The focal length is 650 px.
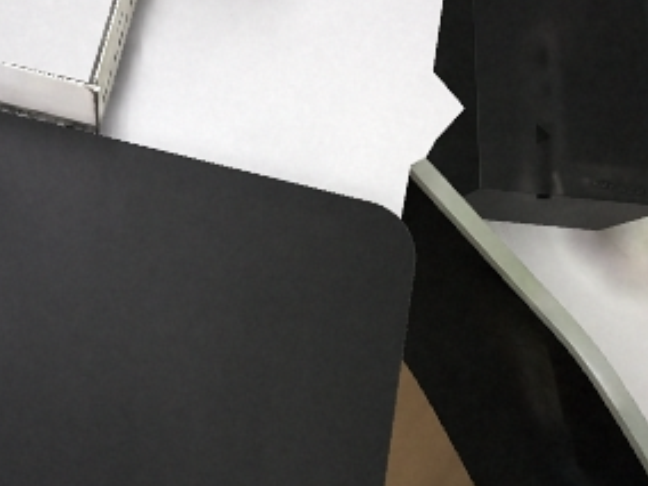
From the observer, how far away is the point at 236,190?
1.966 feet

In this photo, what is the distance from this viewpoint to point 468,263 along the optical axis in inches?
37.11

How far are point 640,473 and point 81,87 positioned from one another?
830mm

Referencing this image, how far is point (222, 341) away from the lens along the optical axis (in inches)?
22.45

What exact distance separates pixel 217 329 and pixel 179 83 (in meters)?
0.246

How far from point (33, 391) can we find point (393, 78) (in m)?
0.465

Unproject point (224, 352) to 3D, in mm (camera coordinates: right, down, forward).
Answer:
(-89, 96, 569)

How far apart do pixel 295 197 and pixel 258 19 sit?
198mm

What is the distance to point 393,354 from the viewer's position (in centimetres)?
61.5

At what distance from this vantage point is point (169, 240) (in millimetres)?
572

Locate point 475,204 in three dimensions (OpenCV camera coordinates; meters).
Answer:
(0.223, -0.062, 1.065)

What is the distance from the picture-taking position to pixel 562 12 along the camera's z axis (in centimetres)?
107.8

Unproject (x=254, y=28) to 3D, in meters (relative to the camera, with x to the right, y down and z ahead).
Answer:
(-0.073, -0.221, 0.660)

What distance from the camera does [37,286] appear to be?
0.530m

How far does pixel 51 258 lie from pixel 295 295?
221mm

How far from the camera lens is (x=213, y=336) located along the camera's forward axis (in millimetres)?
568

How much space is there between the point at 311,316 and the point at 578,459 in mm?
613

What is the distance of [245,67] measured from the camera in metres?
0.649
